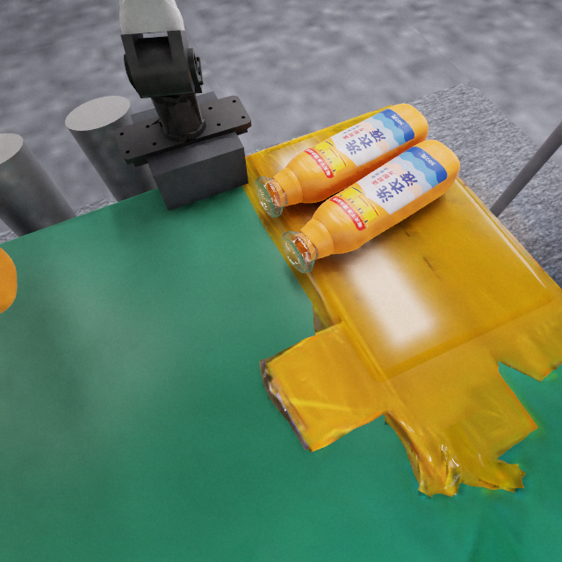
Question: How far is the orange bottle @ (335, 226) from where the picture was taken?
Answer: About 48.7 cm.

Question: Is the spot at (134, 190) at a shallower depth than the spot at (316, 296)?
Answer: No.

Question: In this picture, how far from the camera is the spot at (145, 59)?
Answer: About 41.6 cm.

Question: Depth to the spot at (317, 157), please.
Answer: About 54.2 cm.

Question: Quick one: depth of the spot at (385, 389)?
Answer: About 45.8 cm.

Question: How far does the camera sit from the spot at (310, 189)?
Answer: About 53.7 cm.

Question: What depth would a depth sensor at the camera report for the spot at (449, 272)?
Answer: About 52.9 cm.

